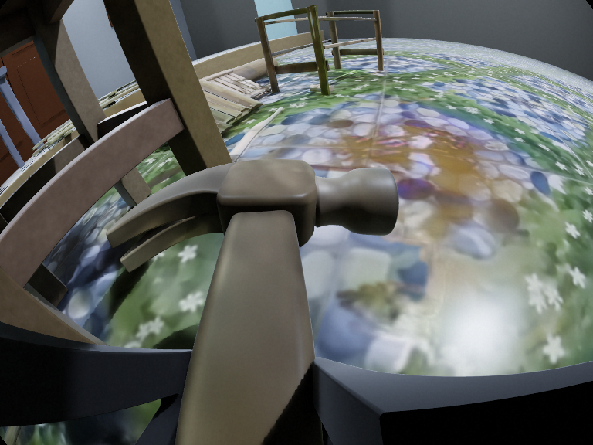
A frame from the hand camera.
How much farther the thin pale strip near column 244, row 141 is than the spot at column 230, row 317 from the camera: 0.344 m.
Of the lavender-blue chair near column 35, row 137 and the spot at column 197, row 161, the camera is farther from the lavender-blue chair near column 35, row 137.
The estimated depth of the spot at column 313, row 25 from the camera is 0.430 m.
